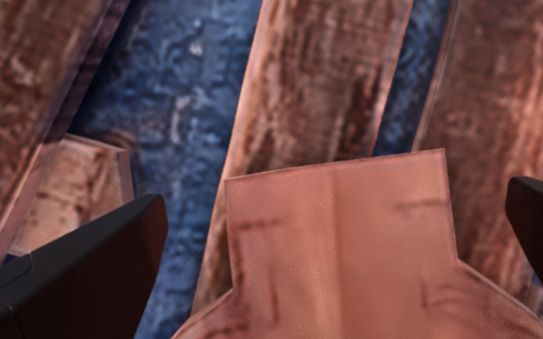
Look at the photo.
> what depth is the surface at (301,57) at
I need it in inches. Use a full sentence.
In this image, the depth of the surface at (301,57) is roughly 6.3 in.
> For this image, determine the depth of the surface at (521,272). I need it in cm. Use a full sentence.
The surface at (521,272) has a depth from the camera of 15.7 cm.
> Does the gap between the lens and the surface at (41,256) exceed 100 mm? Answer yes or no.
no
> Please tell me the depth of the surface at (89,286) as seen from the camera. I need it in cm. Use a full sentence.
The surface at (89,286) sits 8.1 cm from the camera.
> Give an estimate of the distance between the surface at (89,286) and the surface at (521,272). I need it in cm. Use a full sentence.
The distance from the surface at (89,286) to the surface at (521,272) is 14.5 cm.
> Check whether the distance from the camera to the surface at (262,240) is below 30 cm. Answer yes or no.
yes
